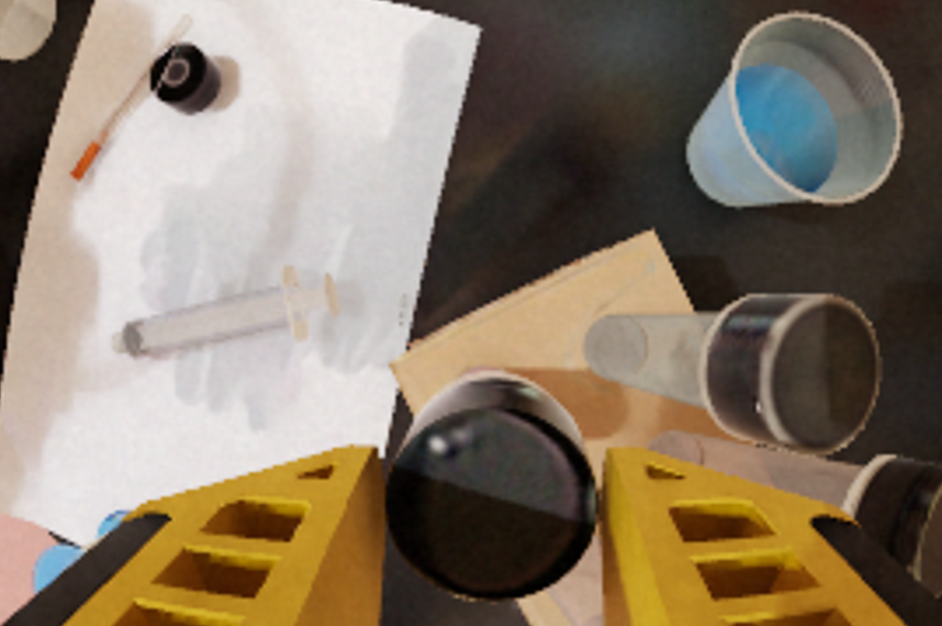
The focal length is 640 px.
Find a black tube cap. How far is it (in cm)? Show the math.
Position in the image: (509, 463)
Edge pixels: (385, 489), (598, 489)
Size in pixels = 598 − 385 = 213 px
Actual size ≈ 2.9 cm
Distance = focal length × actual size ÷ size in pixels = 640 × 2.9 ÷ 213 = 8.7 cm
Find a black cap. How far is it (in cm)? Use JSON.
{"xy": [176, 68], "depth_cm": 25.5}
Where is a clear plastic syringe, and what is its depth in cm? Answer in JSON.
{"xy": [204, 319], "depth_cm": 25.4}
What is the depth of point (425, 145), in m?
0.277
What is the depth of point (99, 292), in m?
0.271
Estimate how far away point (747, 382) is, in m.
0.107
